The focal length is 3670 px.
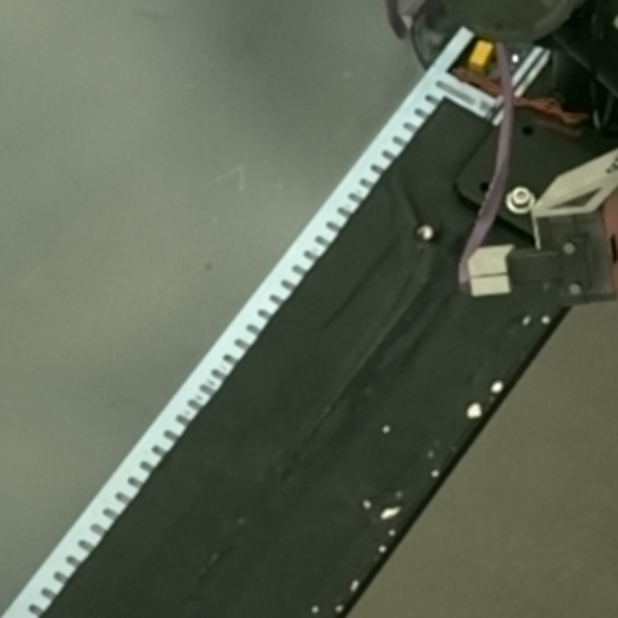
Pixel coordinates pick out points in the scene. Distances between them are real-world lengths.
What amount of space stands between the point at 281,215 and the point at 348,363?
92 millimetres

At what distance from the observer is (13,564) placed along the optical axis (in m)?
1.760

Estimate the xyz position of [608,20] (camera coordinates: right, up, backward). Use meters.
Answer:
(0.117, 0.113, -1.428)

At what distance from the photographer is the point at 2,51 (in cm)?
190.3

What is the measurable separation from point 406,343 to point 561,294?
1.101 ft

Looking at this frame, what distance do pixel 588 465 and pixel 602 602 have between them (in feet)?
0.239

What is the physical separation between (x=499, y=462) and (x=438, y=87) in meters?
0.214

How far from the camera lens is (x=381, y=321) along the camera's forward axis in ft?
5.953

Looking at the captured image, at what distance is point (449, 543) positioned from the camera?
1.761 meters

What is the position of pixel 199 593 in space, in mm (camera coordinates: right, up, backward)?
(-52, -135, -1749)

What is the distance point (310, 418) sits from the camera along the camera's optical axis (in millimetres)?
1791

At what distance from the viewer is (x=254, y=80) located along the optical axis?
1.888 m

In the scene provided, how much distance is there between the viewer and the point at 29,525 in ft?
5.806

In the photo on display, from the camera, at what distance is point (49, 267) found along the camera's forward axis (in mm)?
1839

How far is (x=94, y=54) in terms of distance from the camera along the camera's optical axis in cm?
190.0

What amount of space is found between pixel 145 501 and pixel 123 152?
20.0 centimetres

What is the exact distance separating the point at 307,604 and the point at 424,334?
0.510 ft

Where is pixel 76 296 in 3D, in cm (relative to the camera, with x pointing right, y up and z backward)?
(-11.5, 0.6, -183.0)
